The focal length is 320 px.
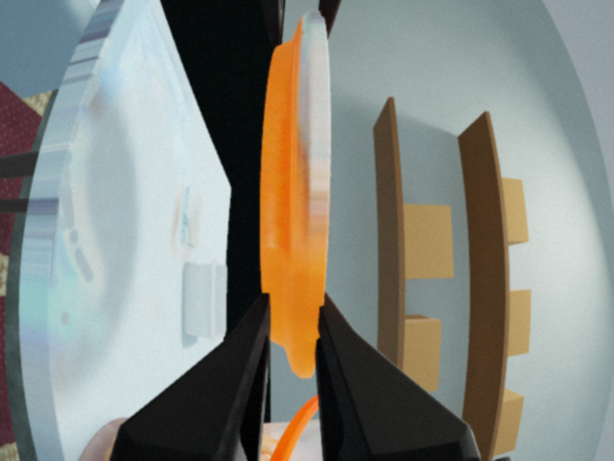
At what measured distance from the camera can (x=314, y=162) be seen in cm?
8.5

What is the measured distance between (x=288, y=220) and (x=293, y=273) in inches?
0.63

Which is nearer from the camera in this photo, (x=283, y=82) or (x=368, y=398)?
(x=368, y=398)

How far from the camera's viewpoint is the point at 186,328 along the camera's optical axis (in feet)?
1.23

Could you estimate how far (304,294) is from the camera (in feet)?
0.31

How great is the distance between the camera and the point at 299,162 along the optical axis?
88 millimetres

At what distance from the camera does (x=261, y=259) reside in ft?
0.36

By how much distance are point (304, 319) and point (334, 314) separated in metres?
0.01

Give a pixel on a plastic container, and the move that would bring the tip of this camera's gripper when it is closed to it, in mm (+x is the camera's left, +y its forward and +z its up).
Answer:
(200, 279), offset (129, 268, -34)

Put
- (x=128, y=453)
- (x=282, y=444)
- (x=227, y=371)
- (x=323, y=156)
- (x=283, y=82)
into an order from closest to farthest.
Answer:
(x=128, y=453)
(x=227, y=371)
(x=323, y=156)
(x=283, y=82)
(x=282, y=444)

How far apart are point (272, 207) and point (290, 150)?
0.02 metres

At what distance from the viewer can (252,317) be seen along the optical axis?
0.09 meters

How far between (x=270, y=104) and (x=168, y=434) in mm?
102

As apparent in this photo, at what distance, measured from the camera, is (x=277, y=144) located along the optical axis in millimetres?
101

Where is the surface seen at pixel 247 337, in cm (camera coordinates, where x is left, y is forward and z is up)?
(1.5, 7.9, -2.8)

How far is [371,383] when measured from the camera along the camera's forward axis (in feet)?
0.18

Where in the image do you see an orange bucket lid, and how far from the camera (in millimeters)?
(305, 123), 87 millimeters

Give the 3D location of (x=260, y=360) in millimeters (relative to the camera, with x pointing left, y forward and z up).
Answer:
(16, 100, -44)

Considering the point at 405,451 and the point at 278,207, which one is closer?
the point at 405,451
